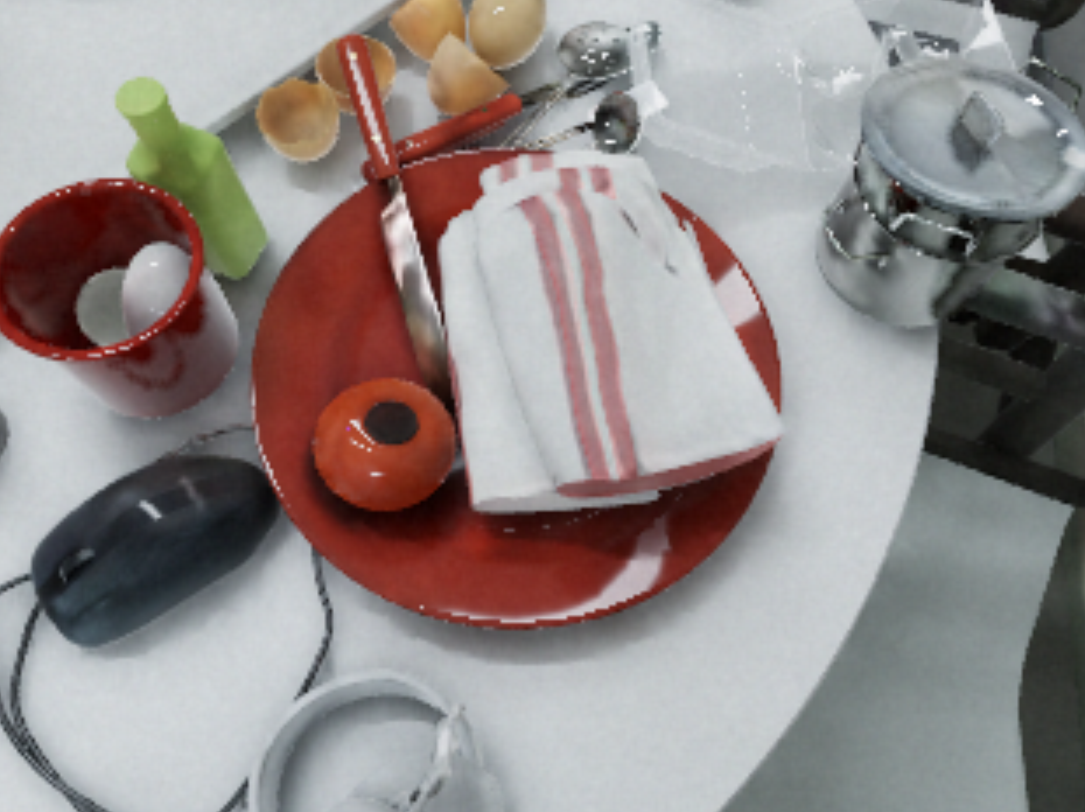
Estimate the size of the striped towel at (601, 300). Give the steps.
True size ≈ 16.7 cm
Endpoints: (539, 154), (681, 485)
Size in pixels = √((681 - 539)² + (485 - 154)²) = 360 px
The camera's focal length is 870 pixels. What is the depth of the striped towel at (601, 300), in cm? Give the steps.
Distance = focal length × true size / size in pixels = 870 × 16.7 / 360 = 40.4 cm
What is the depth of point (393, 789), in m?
0.314
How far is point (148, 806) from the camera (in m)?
0.363
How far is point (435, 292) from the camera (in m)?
0.457
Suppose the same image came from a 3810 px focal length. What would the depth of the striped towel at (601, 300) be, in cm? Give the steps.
Distance = focal length × true size / size in pixels = 3810 × 16.7 / 360 = 176.7 cm
